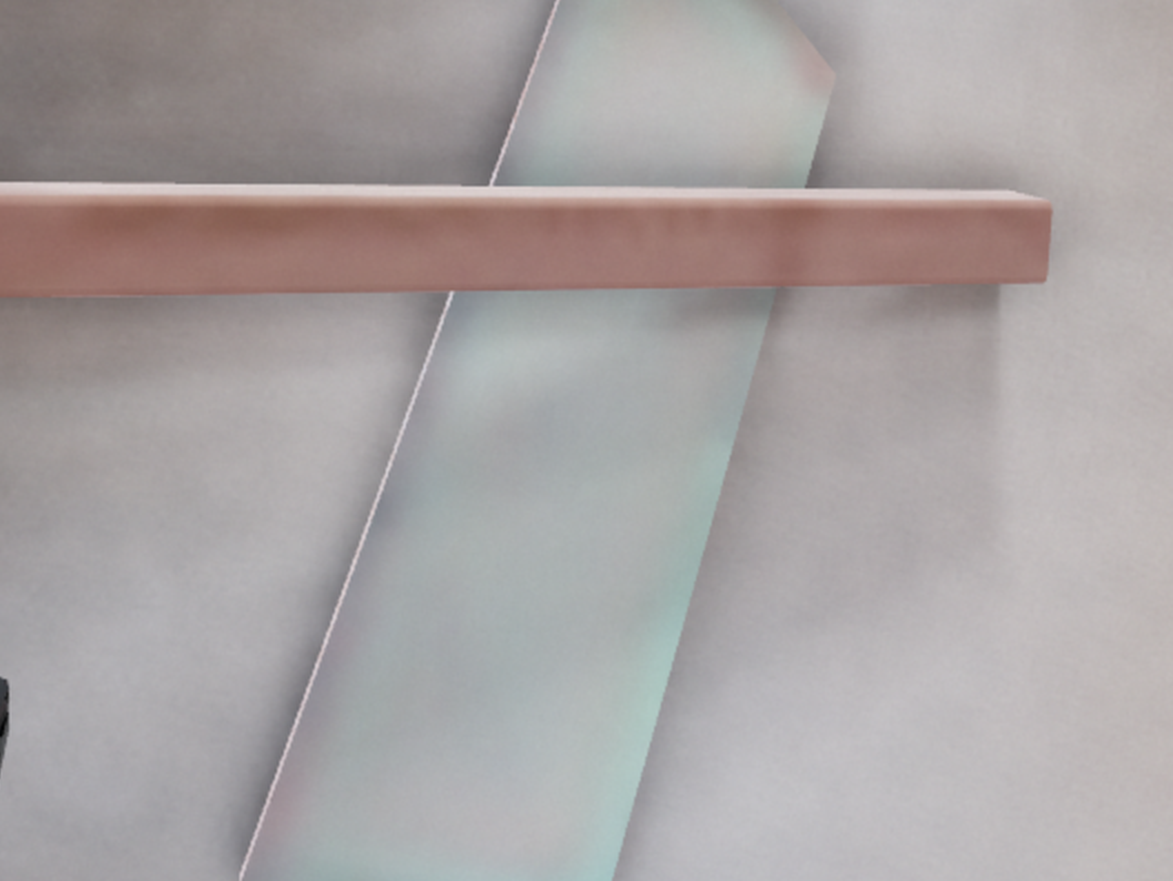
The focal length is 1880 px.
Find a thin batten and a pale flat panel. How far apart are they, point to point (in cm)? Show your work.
Thin batten: pixel (626, 229), depth ≈ 25.4 cm
Pale flat panel: pixel (617, 398), depth ≈ 27.2 cm
Offset in the image plane ≈ 2.5 cm
Depth offset = 27.2 - 25.4 = 1.8 cm
Straight-line distance = sqrt(offset in the image plane^2 + depth offset^2) = sqrt(2.5^2 + 1.8^2) = 3.1 cm
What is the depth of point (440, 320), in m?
0.272
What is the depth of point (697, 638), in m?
0.276
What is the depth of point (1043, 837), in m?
0.286
